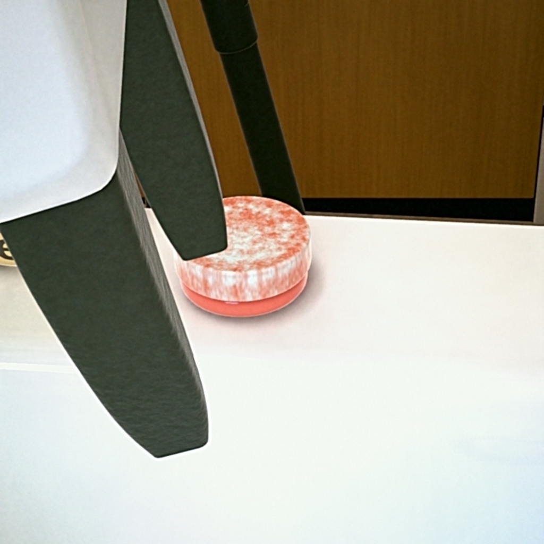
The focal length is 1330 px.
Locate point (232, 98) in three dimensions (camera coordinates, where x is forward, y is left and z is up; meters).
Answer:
(1.143, 0.034, 0.149)

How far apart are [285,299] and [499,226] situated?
0.325ft

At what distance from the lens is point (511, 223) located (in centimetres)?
202.5

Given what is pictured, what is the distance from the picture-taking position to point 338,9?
73.21 inches

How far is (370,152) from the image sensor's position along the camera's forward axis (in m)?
1.989

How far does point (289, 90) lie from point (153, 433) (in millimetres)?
1686

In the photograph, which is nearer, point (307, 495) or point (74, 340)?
point (74, 340)

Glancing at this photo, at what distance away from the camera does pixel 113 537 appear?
1.624 ft

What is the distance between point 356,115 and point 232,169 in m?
0.216

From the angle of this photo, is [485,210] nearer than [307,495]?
No

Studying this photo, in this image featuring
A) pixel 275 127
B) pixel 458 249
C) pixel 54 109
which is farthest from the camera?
pixel 275 127

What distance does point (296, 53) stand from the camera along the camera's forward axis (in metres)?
1.908

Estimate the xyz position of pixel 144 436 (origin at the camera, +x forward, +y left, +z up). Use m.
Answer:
(0.288, 0.028, -0.036)

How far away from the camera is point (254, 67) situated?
3.680ft

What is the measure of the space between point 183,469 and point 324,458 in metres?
0.052

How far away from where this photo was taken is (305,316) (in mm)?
473

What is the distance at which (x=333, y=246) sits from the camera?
1.672ft

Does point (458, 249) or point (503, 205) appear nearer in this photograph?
point (458, 249)

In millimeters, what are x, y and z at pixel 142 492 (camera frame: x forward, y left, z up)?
(483, 47, -80)

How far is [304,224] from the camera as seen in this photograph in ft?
1.576

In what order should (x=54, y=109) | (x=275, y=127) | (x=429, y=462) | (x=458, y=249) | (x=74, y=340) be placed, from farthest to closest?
(x=275, y=127)
(x=458, y=249)
(x=429, y=462)
(x=74, y=340)
(x=54, y=109)

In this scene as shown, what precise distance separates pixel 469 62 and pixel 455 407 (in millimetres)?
1490
